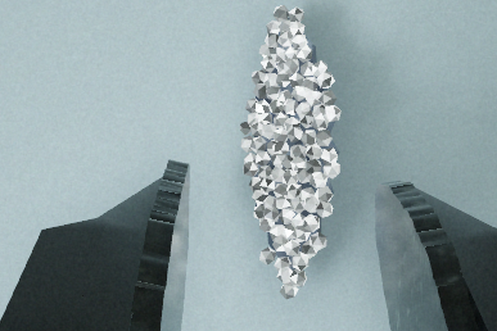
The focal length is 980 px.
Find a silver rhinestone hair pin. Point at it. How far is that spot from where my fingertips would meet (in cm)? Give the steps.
Where the fingertips would meet: at (281, 198), depth ~ 13.4 cm
Silver rhinestone hair pin: at (303, 122), depth ~ 14.0 cm
Ahead = object depth - fingertip depth = 14.0 - 13.4 = 0.6 cm
Right of the fingertips ~ 0.4 cm
Down from the fingertips ~ -1.1 cm
Straight-line distance = sqrt(ahead**2 + right**2 + down**2) = sqrt(0.6**2 + 0.4**2 + (-1.1)**2) = 1.3 cm
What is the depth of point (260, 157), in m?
0.145
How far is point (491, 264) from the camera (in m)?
0.093
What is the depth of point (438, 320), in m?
0.090
